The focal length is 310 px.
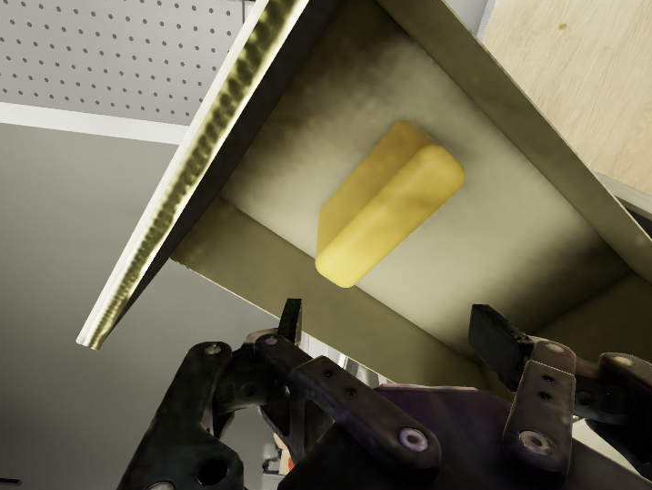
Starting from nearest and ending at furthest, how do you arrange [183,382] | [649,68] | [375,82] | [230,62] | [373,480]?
[373,480] < [183,382] < [230,62] < [375,82] < [649,68]

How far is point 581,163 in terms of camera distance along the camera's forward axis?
281mm

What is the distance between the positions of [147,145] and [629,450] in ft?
5.682

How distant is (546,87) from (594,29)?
9.2cm

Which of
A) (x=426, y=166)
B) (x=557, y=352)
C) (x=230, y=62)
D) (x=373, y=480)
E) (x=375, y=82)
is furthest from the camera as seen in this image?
(x=375, y=82)

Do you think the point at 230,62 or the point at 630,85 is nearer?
the point at 230,62

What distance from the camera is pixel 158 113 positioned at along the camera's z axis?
1.754 feet

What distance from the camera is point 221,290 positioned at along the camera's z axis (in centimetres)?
191.4

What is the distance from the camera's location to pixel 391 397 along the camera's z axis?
0.286 feet

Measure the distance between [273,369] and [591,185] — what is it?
0.369 meters

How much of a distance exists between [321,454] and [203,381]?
0.127ft

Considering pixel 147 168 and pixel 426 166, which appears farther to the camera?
pixel 147 168

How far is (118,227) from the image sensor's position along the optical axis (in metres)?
1.686

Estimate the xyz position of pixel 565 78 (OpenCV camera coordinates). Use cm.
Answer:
(39.6, -27.5, 51.7)

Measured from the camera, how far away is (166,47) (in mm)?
483

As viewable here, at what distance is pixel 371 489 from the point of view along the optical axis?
6.1 cm

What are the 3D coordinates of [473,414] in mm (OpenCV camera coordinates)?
(38, 44, 82)

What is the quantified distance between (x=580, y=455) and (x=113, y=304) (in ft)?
0.820

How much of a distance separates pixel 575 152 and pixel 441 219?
0.758ft

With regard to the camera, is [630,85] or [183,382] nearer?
[183,382]

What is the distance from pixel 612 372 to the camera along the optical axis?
0.103m

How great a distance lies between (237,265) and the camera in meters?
0.397

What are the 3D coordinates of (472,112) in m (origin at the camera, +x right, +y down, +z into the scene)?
(0.194, -0.176, 0.414)
